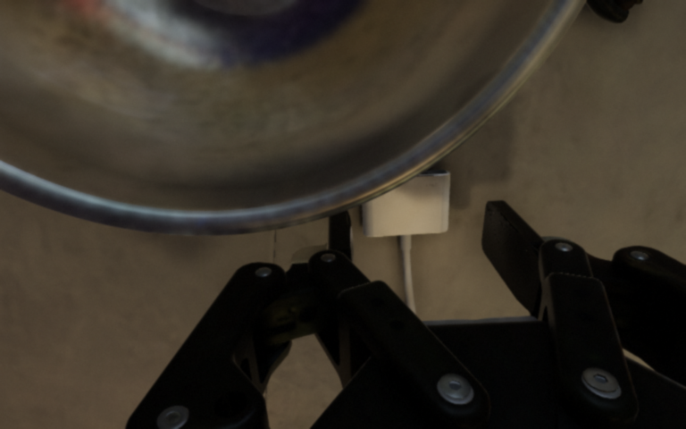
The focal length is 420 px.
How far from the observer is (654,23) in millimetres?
168

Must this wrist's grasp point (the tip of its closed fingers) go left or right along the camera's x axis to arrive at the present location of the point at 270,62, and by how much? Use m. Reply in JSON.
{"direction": "left", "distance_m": 0.056}

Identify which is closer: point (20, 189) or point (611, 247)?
point (20, 189)

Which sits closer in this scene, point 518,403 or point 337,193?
point 518,403

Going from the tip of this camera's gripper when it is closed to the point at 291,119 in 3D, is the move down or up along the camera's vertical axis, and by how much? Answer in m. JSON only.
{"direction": "up", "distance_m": 0.036}

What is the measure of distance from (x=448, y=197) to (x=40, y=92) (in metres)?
0.149

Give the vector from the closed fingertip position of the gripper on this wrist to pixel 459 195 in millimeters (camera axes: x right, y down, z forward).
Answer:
(23, -11, 17)

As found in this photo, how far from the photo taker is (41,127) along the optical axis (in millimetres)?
117

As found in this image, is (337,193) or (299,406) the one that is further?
(299,406)

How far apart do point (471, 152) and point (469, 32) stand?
2.67 inches

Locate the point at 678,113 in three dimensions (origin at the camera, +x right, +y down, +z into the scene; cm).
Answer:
(14.5, -4.3, 18.1)

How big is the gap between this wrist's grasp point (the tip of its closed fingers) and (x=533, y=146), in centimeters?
6.4

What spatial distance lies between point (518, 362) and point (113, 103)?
0.455ft

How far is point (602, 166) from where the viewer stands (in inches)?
7.37

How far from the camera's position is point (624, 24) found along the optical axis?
16.8 cm

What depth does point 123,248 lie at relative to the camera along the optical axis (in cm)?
18.7

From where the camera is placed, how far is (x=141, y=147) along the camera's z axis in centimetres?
13.0

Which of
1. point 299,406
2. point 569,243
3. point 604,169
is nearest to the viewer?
point 569,243

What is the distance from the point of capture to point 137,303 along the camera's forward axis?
0.644 feet

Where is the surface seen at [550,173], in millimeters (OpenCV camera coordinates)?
(92, -18, 187)

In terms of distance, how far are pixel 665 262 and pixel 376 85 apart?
0.321 feet

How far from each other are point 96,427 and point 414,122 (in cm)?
22.6

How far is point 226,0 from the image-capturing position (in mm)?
156

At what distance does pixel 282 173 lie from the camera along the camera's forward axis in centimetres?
12.3

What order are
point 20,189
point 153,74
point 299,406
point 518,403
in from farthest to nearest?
point 299,406 → point 153,74 → point 20,189 → point 518,403

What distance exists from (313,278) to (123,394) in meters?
0.159

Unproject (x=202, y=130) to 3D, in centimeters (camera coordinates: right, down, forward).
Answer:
(-4.8, -2.8, 14.2)
